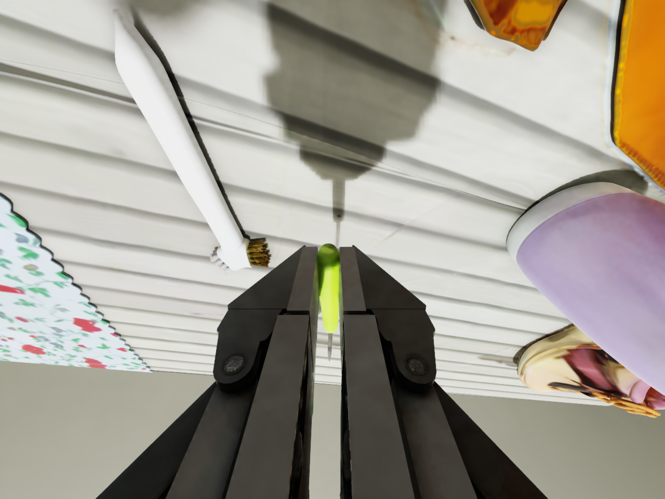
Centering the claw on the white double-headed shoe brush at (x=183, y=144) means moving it 3.3 in left and 1.9 in up.
